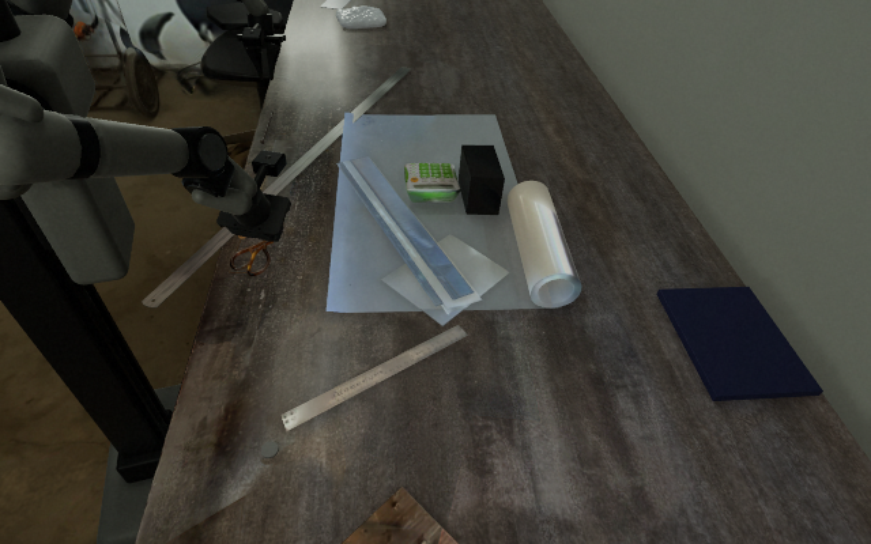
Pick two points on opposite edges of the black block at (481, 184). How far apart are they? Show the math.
Actual size ≈ 14.3 cm
Endpoints: (481, 145), (481, 214)
Size in pixels = 214 - 145 = 69 px
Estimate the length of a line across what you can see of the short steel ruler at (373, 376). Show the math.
Actual size ≈ 30.3 cm
Endpoints: (284, 423), (463, 329)
Size in pixels = √((463 - 284)² + (423 - 329)²) = 202 px
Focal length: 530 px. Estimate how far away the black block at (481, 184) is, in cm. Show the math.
Depth = focal length × actual size / size in pixels = 530 × 14.3 / 69 = 109.8 cm
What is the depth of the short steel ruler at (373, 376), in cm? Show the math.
Depth = focal length × actual size / size in pixels = 530 × 30.3 / 202 = 79.5 cm
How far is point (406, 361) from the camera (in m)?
0.797
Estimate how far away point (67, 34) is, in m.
0.785
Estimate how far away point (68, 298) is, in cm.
100.1
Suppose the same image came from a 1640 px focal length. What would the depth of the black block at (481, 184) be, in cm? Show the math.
Depth = focal length × actual size / size in pixels = 1640 × 14.3 / 69 = 339.9 cm
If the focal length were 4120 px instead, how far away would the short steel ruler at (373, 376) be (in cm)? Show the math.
Depth = focal length × actual size / size in pixels = 4120 × 30.3 / 202 = 618.0 cm
